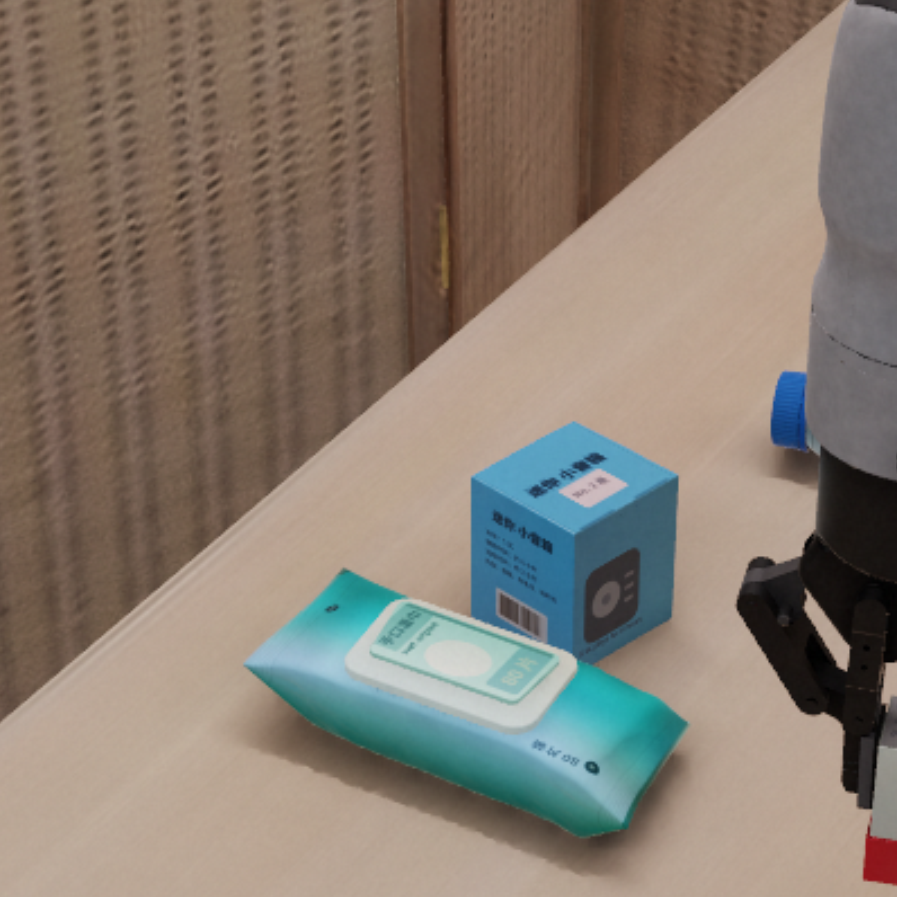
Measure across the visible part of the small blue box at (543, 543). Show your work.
Real size: about 9.7 cm
Endpoints: (471, 543), (675, 543)
Apparent size = 675 - 471 = 204 px
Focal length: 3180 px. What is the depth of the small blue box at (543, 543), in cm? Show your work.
Depth = focal length * real size / apparent size = 3180 * 9.7 / 204 = 151.2 cm
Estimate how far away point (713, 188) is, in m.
1.895
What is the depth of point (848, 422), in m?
1.088
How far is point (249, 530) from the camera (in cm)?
160.5
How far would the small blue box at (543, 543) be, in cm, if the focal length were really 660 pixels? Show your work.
Depth = focal length * real size / apparent size = 660 * 9.7 / 204 = 31.4 cm
